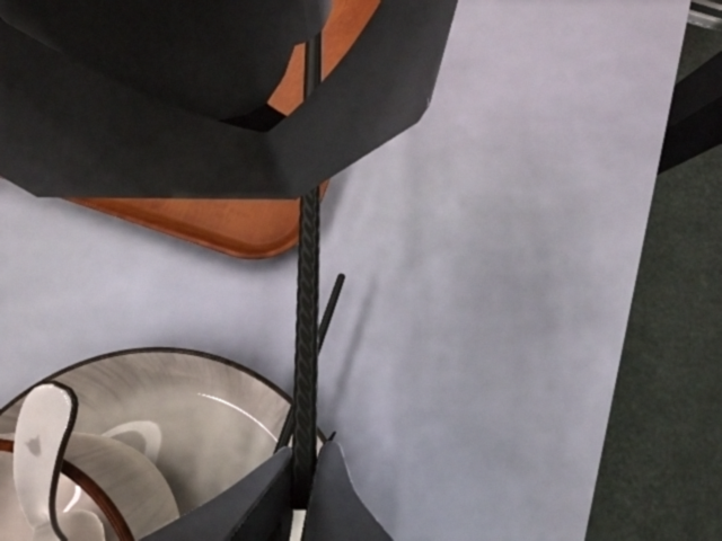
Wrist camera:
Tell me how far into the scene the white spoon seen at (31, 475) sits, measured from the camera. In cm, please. 10.2 centimetres
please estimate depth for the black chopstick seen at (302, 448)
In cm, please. 8.5 centimetres
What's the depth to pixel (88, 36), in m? 0.017 metres
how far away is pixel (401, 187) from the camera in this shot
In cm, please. 19.8 centimetres
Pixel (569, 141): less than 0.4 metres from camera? yep
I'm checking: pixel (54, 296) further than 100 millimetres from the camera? yep
